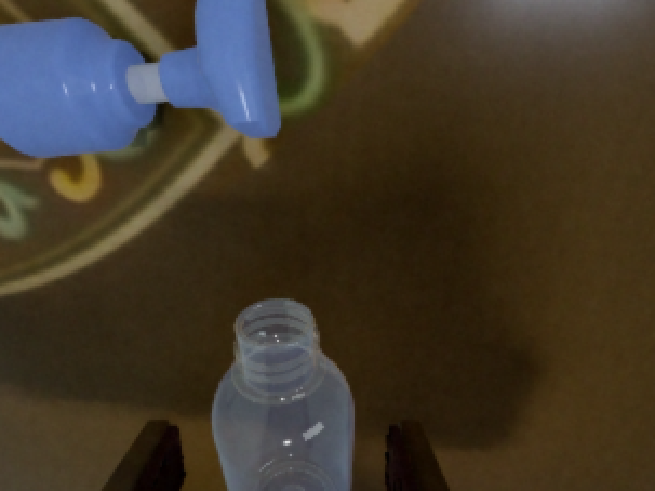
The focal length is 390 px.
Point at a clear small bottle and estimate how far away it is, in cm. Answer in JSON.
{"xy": [271, 450], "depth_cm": 8.0}
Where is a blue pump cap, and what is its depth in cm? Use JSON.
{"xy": [59, 96], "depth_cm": 5.9}
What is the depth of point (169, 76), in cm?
6.1
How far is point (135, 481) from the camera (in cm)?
7.7
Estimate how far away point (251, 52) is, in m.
0.056
